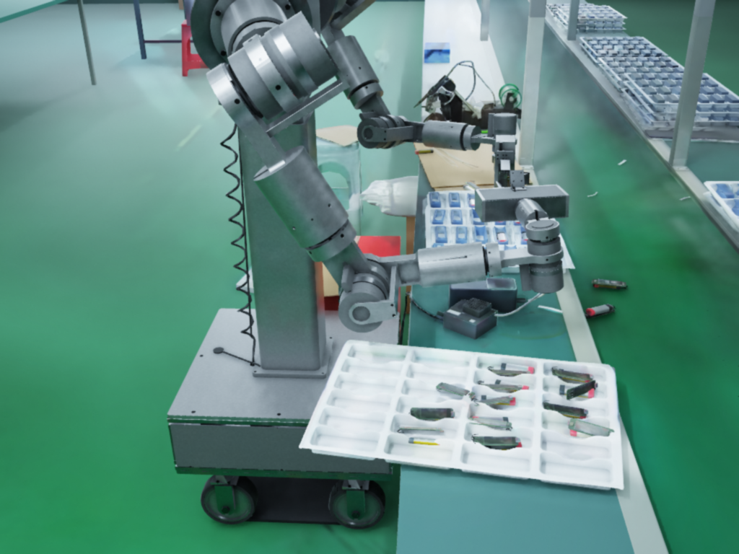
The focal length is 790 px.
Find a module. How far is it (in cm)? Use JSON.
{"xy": [582, 392], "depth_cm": 127.4}
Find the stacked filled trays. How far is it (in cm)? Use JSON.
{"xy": [656, 90], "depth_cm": 282.1}
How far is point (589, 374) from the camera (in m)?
1.325
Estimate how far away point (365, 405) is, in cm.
127.3
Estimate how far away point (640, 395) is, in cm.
133.2
